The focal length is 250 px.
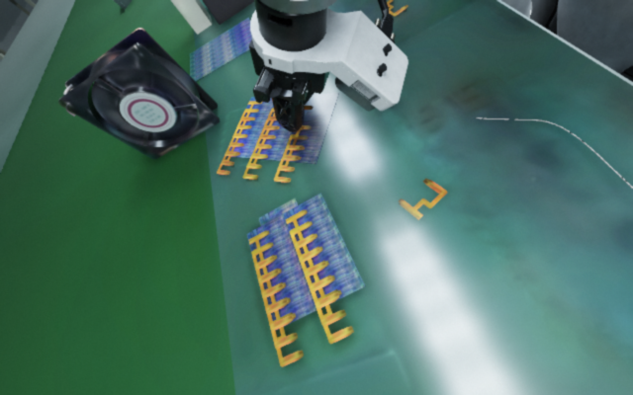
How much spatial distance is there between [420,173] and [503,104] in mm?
96

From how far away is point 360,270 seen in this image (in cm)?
21.1

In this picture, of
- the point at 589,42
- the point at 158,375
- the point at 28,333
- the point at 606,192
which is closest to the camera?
the point at 606,192

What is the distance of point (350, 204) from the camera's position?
238 millimetres

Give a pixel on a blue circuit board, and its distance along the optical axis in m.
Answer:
[214,51], 0.449 m

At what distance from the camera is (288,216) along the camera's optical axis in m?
0.253

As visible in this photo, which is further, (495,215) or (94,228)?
(94,228)

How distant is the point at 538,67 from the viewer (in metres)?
0.227

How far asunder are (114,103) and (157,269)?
20.9cm

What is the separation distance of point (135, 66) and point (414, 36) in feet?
1.042

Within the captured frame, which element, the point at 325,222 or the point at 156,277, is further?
the point at 156,277

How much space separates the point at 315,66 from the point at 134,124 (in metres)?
0.278

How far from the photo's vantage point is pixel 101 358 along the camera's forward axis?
26.8cm

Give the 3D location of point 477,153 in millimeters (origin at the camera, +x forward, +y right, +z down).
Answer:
(215, 138, -38)

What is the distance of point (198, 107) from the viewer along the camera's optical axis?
0.332 m

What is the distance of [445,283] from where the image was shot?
18.5cm

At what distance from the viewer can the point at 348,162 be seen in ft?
0.845

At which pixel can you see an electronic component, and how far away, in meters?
(257, 118), 0.332 meters

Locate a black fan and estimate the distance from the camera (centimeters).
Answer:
(127, 100), 29.8 centimeters

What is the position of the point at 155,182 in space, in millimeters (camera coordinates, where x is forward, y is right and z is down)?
(359, -230, -22)
